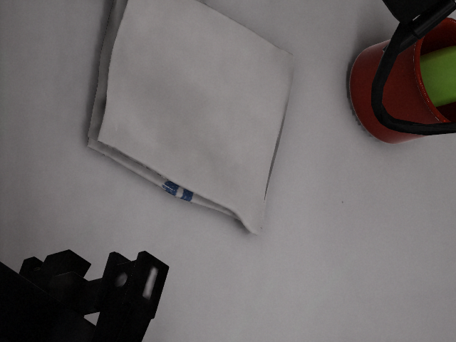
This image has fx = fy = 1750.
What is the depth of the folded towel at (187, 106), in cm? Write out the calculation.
Physical span ≈ 14.1 cm
Edges: (170, 193), (209, 5)
Span in pixels = √((209 - 170)² + (193 - 5)²) = 192 px
Depth = focal length · physical span / span in pixels = 1750 · 14.1 / 192 = 128.5 cm
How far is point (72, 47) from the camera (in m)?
1.21
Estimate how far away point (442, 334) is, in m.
1.42
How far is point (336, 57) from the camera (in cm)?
139.3
